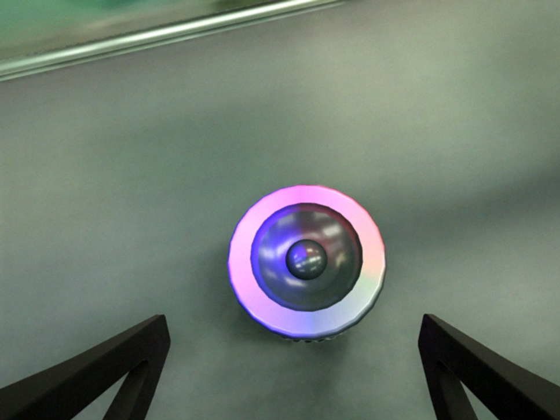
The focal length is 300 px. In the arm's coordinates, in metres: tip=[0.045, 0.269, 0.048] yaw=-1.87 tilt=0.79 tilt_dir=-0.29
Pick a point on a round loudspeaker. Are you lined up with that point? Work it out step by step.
Round loudspeaker: at (336, 264)
Going straight down, the gripper lands at: (297, 332)
Gap right in the picture: about 0.016 m
Gap up in the picture: about 0.023 m
Picture right, in the arm's axes = (cos(yaw), sin(yaw)) = (cos(-1.87), sin(-1.87)) = (-0.295, -0.956)
Picture up, in the arm's axes = (-sin(yaw), cos(yaw)) = (0.956, -0.295)
Move = gap right * picture right + gap up * picture up = 0.016 * (-0.295, -0.956) + 0.023 * (0.956, -0.295) = (0.017, -0.022) m
Goal = tip + move = (0.045, 0.269) + (0.017, -0.022) = (0.062, 0.247) m
Distance to move = sqrt(0.017^2 + (-0.022)^2) = 0.028 m
Lined up (within 0.02 m)? 0.028 >= 0.02, so no
